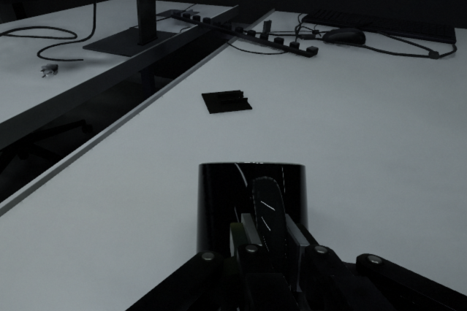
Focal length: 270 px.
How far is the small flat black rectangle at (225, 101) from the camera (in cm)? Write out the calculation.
Real size ≈ 7.7 cm
Endpoints: (205, 103), (247, 99)
Size in the image = √((247 − 205)² + (103 − 99)²) = 42 px
Depth = focal length × real size / size in the image = 270 × 7.7 / 42 = 49.5 cm
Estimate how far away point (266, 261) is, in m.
0.105
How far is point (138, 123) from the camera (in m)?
0.445
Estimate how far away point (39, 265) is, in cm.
24.8
